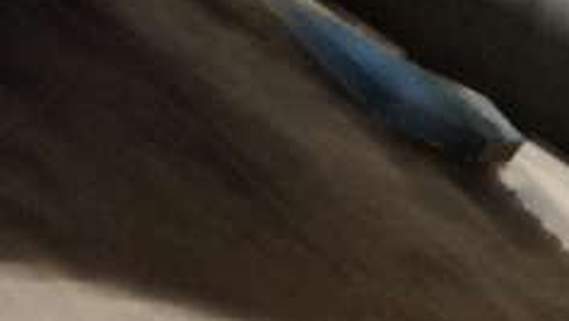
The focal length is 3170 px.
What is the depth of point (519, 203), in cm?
59.7
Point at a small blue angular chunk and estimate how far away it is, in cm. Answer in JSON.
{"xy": [435, 102], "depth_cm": 59.7}
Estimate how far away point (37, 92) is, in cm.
46.4
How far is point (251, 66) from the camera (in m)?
0.558
